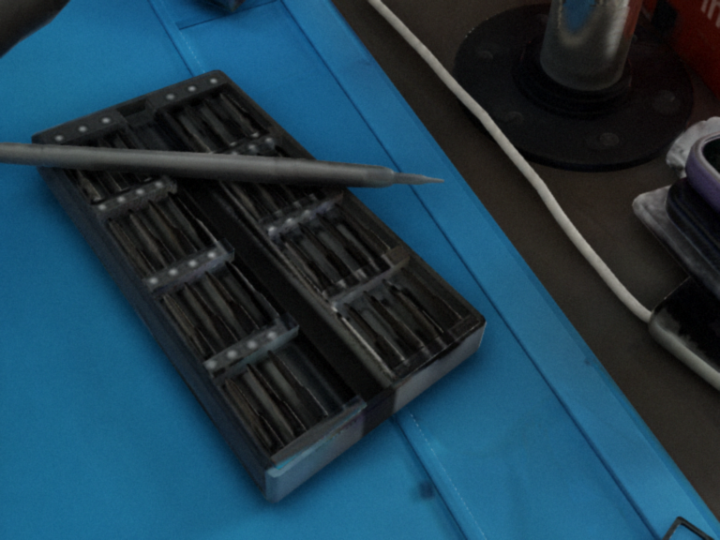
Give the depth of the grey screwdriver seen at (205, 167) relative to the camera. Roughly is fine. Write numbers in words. Thirty-eight centimetres.
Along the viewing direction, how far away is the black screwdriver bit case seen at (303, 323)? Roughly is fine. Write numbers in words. Thirty-five centimetres.
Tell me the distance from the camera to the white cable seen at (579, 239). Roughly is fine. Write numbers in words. Thirty-nine centimetres.
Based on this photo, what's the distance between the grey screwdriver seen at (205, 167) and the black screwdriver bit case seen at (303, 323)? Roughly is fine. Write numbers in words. Seven centimetres.
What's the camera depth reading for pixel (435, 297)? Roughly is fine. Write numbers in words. Thirty-five centimetres.
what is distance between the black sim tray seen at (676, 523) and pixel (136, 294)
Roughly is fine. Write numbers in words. Seventeen centimetres.
